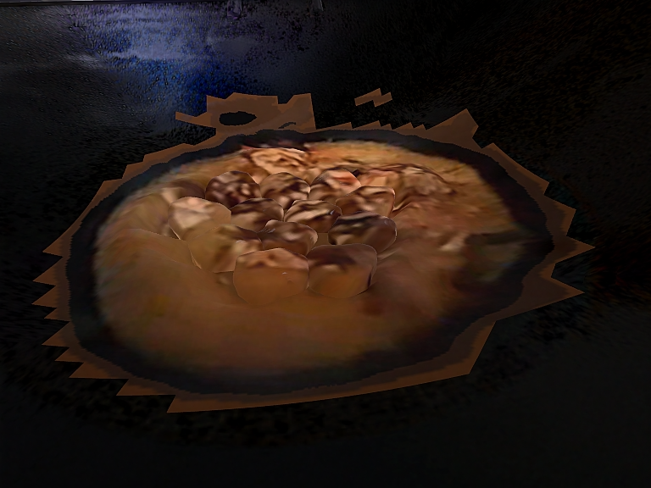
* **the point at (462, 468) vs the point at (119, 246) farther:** The point at (119, 246).
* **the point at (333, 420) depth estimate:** 8 centimeters.
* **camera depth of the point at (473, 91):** 24 centimeters.
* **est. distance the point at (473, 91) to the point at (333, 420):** 24 centimeters.
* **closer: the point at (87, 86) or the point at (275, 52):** The point at (87, 86).
